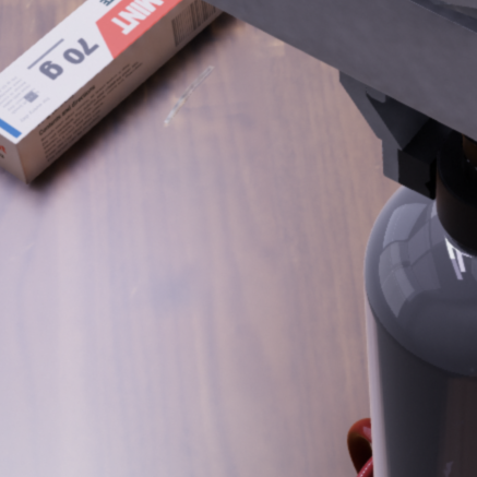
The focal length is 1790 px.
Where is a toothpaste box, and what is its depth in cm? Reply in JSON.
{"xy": [103, 48], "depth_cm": 79.6}
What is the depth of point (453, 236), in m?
0.449
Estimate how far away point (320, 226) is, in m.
0.779
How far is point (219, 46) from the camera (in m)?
0.837
